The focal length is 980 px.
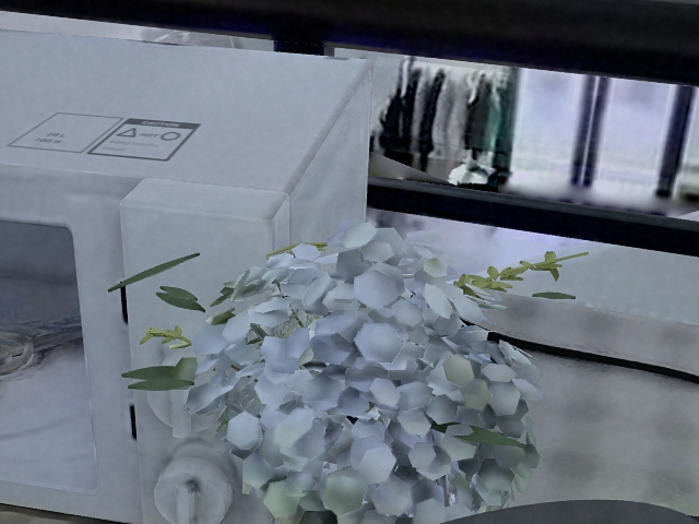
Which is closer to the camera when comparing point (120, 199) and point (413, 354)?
point (413, 354)

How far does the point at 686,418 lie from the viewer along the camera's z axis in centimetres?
79.8

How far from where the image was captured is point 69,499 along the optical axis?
0.634 m

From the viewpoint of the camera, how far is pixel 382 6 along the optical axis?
1.001 meters

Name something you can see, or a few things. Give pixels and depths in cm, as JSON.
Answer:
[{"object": "turntable roller support", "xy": [22, 347], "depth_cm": 76.6}, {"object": "pale blue artificial flowers", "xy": [382, 442], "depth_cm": 29.9}, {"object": "black power cord", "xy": [655, 368], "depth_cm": 85.3}]

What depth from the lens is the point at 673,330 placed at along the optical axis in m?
0.927

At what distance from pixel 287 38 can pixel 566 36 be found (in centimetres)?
29.3

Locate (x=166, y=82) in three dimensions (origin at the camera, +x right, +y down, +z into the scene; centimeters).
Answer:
(-12.7, -12.5, 67.7)

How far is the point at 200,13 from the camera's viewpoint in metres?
1.065

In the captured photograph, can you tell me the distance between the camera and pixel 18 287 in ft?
2.872

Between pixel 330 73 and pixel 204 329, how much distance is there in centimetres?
41.2

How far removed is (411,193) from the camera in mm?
1101

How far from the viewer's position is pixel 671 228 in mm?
1030

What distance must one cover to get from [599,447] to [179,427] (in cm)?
37.9

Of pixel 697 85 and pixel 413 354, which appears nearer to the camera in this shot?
pixel 413 354

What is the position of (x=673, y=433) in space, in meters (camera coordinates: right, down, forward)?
(0.258, 0.137, 0.779)

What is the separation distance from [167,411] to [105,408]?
8.9 cm

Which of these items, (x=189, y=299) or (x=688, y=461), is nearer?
(x=189, y=299)
